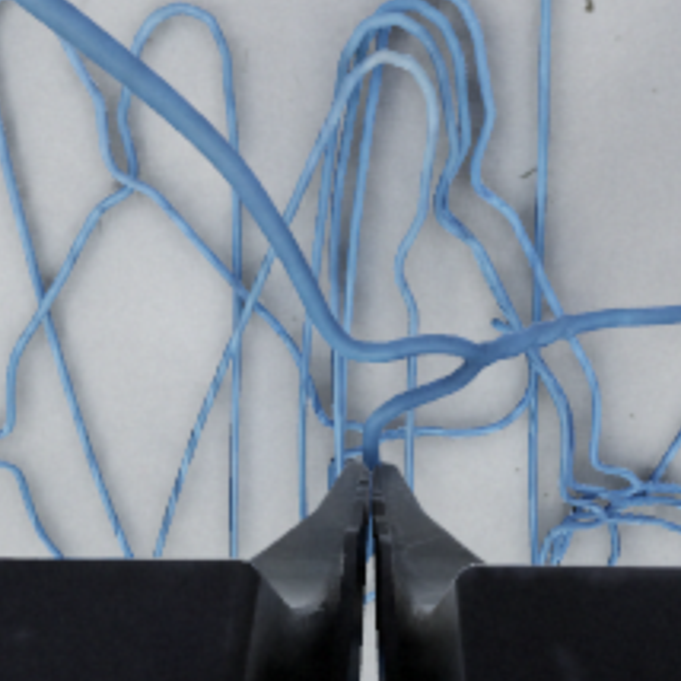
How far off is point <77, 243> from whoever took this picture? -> ~11.8 inches
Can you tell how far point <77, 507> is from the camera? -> ~13.6 inches
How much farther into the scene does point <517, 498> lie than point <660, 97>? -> ~1.9 inches
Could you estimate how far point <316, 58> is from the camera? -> ~11.0 inches
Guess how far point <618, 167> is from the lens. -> ~10.6 inches
